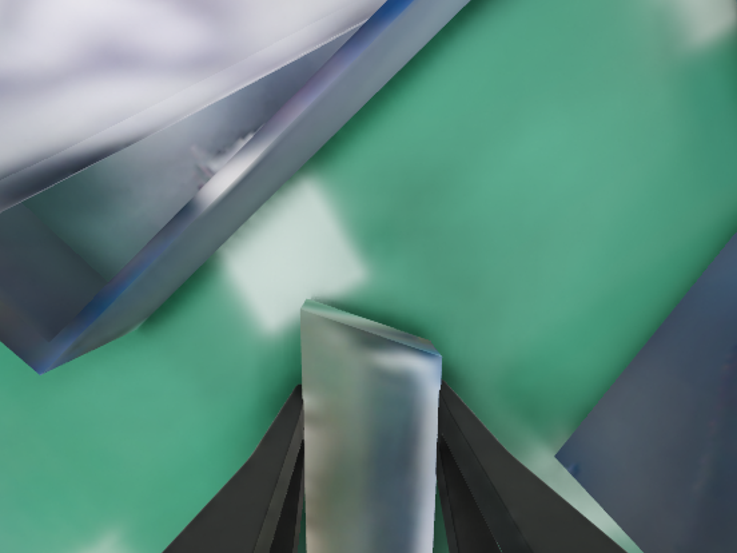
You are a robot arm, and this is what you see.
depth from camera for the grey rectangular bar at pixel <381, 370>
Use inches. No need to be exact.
4

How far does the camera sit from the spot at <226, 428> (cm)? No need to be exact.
11

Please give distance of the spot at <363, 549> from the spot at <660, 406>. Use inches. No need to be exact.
4

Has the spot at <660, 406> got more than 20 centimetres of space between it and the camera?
No.

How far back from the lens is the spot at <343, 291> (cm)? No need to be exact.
11

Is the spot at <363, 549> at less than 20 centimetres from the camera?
Yes.

